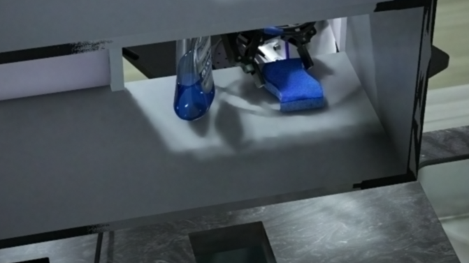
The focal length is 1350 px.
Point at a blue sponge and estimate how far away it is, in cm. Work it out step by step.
Location: (302, 93)
Edge pixels: (264, 87), (317, 81)
Apparent size = √((317 - 264)² + (87 - 81)²) = 53 px
True size ≈ 8.4 cm
Distance = focal length · true size / apparent size = 1350 · 8.4 / 53 = 214.0 cm
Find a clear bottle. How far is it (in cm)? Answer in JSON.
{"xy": [194, 105], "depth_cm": 205.6}
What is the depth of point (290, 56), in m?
3.050
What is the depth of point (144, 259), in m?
2.506
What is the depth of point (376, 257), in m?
2.519
